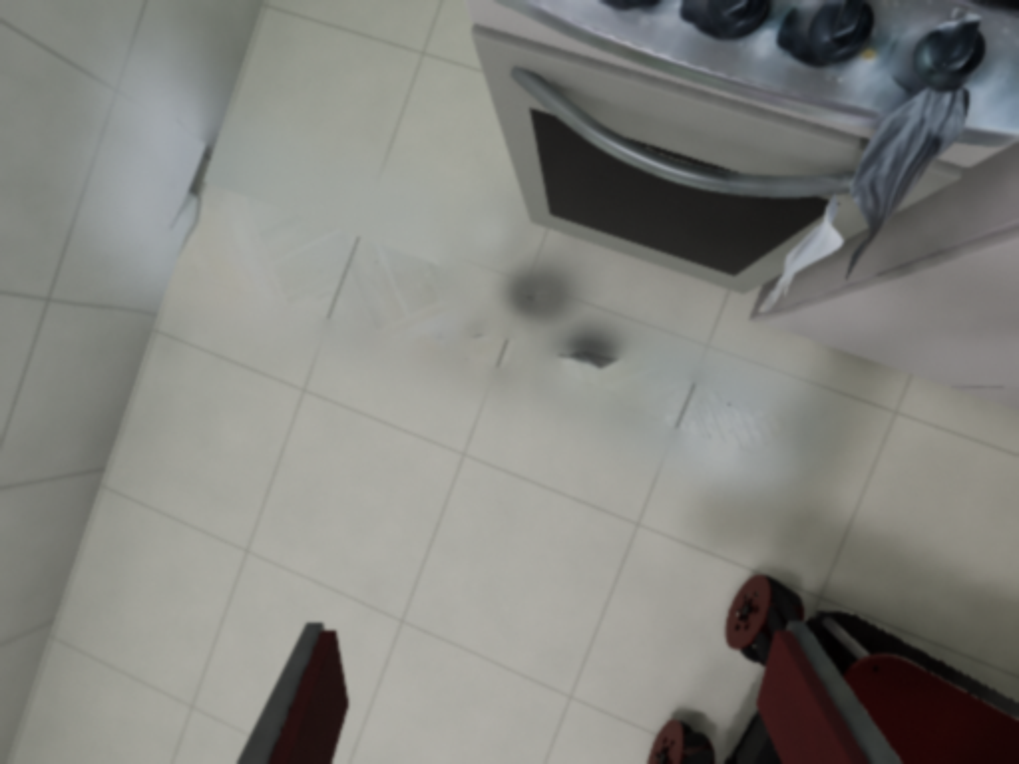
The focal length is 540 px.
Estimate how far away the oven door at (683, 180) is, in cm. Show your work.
True size ≈ 49.6 cm
Endpoints: (499, 126), (861, 232)
Size in the image = √((861 − 499)² + (232 − 126)²) = 377 px
Depth = focal length × true size ÷ size in the image = 540 × 49.6 ÷ 377 = 71.0 cm
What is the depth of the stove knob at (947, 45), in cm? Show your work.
True size ≈ 4.5 cm
Endpoints: (940, 24), (961, 82)
Size in the image = √((961 − 940)² + (82 − 24)²) = 62 px
Depth = focal length × true size ÷ size in the image = 540 × 4.5 ÷ 62 = 39.2 cm
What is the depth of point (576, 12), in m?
0.451
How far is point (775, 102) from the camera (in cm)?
44.5
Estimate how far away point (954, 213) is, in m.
0.584
